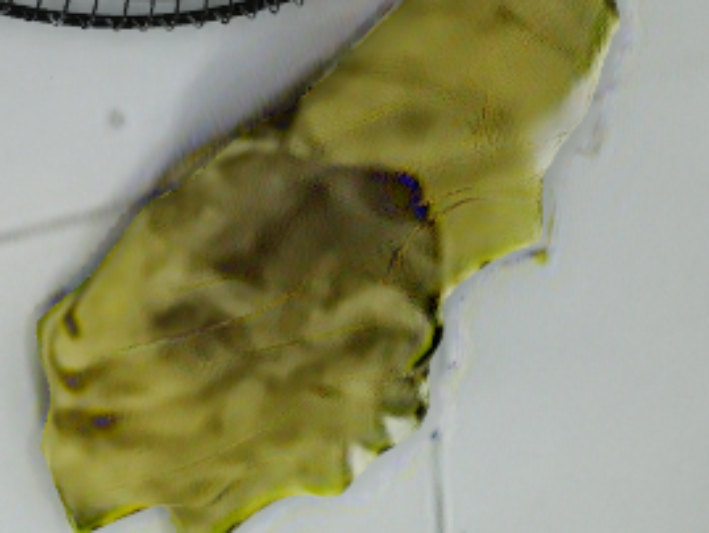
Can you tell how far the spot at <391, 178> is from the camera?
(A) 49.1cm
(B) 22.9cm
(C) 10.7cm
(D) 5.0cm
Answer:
A
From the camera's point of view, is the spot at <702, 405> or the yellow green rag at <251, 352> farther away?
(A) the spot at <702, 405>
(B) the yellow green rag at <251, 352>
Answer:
A
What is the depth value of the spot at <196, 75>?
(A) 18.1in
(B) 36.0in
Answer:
A
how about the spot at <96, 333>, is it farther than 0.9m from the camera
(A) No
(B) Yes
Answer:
A
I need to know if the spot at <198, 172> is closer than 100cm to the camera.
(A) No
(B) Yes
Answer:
B
